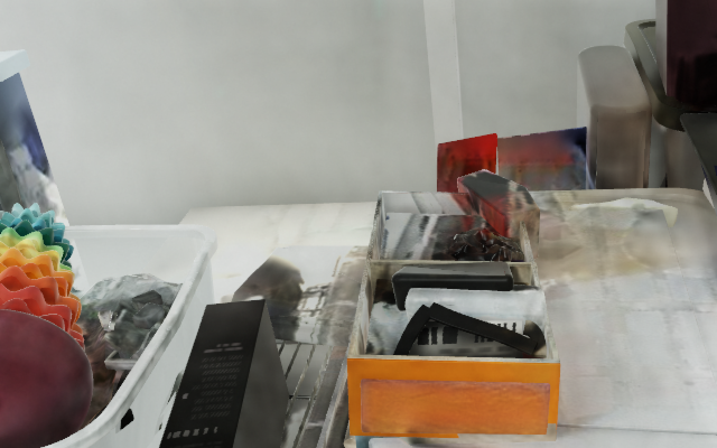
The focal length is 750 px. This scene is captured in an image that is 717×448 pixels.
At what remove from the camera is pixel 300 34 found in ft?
4.364

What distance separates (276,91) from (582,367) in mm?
964

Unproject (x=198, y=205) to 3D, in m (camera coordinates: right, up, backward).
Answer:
(-0.323, 0.037, -1.525)

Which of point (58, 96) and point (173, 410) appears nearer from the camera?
point (173, 410)

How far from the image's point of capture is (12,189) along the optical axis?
3.100 feet

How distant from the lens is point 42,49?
4.642 ft

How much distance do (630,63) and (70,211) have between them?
1.139m

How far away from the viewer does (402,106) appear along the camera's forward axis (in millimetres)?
1366

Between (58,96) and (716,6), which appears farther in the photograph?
(58,96)

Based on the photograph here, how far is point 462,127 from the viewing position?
1.367 metres

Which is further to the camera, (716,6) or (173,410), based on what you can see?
(716,6)

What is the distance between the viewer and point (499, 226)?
0.657 meters

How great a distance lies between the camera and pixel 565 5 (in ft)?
4.081

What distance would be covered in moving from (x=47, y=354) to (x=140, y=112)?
92.7cm

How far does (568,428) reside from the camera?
496 mm

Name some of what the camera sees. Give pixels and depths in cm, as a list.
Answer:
- long black carton (227, 403): 62.7 cm

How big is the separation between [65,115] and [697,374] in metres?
1.288

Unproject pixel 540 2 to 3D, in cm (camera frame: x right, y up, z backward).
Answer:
(30.2, 36.7, -124.8)
